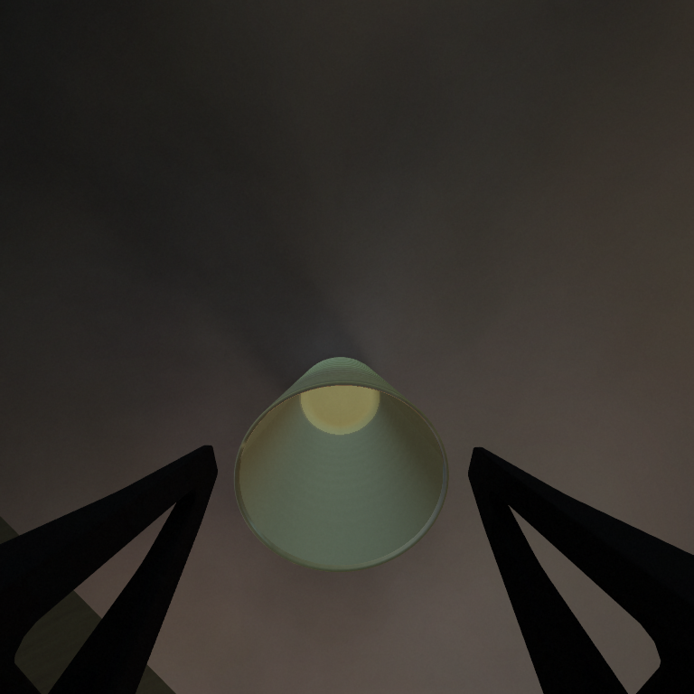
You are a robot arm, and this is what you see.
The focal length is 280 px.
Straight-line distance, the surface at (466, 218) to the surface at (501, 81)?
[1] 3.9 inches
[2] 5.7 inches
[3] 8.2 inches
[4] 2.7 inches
4
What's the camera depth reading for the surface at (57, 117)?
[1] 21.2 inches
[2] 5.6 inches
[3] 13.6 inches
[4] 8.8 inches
2
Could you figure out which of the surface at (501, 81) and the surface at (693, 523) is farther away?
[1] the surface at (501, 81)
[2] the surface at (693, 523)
2
